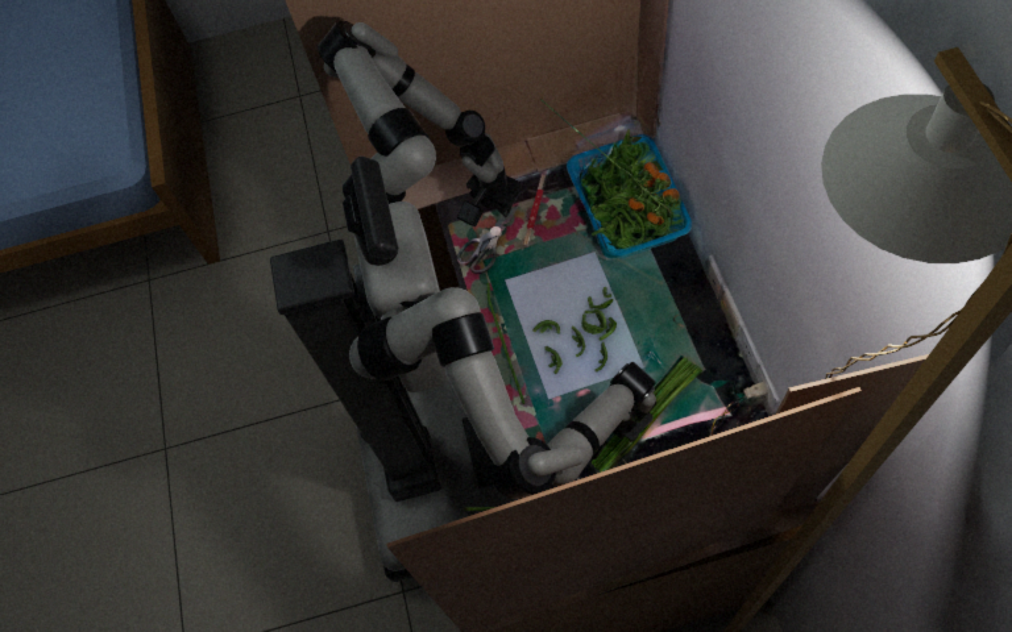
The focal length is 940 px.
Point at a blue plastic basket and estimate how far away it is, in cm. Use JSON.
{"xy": [576, 163], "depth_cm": 215.1}
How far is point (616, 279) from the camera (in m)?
2.061
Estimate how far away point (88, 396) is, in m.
2.878
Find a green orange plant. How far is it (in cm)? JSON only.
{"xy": [670, 198], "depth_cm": 201.3}
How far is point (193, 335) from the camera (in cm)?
294.5
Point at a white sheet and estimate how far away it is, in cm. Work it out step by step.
Pixel: (533, 292)
Opposite edges: (527, 341), (619, 307)
Size in pixels = √((619 - 527)² + (341 - 307)²) = 98 px
Physical size ≈ 21.2 cm
Depth = focal length · physical size / size in pixels = 940 · 21.2 / 98 = 203.3 cm
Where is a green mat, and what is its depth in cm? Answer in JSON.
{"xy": [668, 328], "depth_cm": 199.6}
